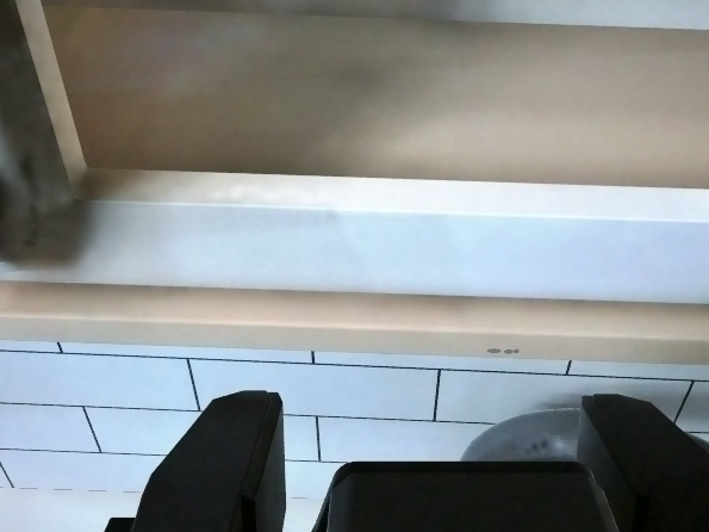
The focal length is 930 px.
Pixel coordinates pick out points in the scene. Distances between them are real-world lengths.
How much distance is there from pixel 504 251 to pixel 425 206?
18mm

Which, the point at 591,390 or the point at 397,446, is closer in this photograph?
the point at 591,390

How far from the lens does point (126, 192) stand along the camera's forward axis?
6.68 inches

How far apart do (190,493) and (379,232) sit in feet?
0.20

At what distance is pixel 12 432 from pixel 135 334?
0.26 meters

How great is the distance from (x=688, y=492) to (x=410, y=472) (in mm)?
54

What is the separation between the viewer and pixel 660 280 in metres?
0.18

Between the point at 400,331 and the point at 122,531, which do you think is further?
the point at 400,331

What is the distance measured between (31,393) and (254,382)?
94mm

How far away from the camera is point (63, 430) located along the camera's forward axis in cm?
41.1

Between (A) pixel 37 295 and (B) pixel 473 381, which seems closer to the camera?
(A) pixel 37 295

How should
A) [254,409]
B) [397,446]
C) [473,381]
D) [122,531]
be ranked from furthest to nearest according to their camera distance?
[397,446] > [473,381] > [254,409] > [122,531]

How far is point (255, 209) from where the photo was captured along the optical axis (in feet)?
0.55

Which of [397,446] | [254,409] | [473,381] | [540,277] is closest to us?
[254,409]

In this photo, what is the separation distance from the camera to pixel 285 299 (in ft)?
0.61

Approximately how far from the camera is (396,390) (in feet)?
1.23

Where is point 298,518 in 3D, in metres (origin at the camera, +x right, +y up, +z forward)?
(-0.026, -0.118, 0.439)

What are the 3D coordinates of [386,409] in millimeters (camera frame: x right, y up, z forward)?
(13, -59, 385)

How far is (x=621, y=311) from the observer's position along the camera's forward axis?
0.596ft

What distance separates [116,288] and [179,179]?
0.03 meters

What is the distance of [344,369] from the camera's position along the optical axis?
365mm

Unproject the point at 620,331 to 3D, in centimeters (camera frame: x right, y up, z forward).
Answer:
(5.1, -1.3, 17.8)

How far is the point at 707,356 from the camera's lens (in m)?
0.18
